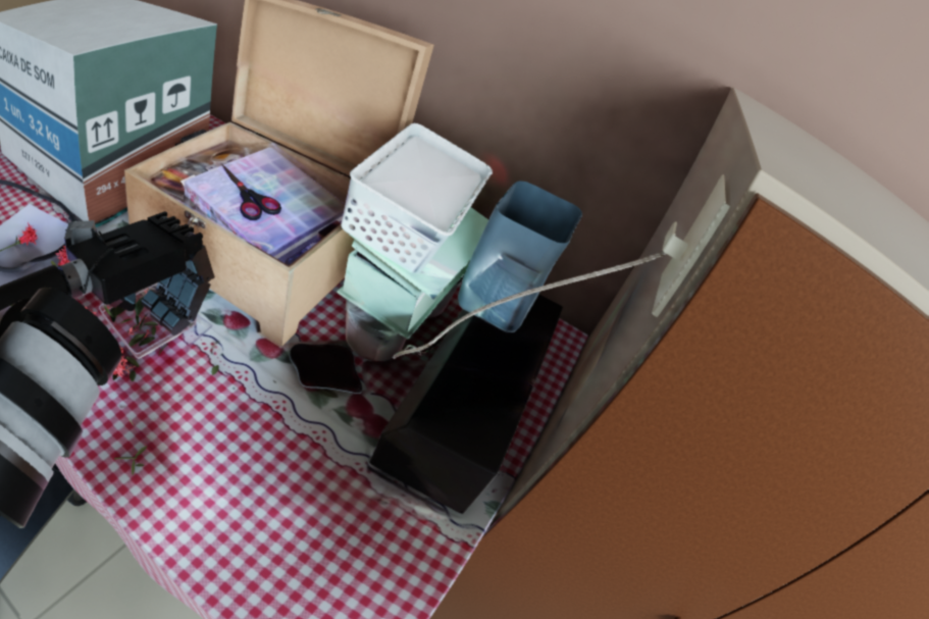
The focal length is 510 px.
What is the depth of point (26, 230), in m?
0.747
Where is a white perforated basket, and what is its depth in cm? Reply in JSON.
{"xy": [354, 198], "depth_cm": 61.8}
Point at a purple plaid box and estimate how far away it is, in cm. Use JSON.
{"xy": [277, 233], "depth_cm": 74.0}
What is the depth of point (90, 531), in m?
0.996
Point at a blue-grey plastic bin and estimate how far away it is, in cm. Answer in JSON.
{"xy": [496, 260], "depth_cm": 64.1}
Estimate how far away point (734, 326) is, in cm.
33.5
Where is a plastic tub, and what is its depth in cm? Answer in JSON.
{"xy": [367, 332], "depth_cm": 71.6}
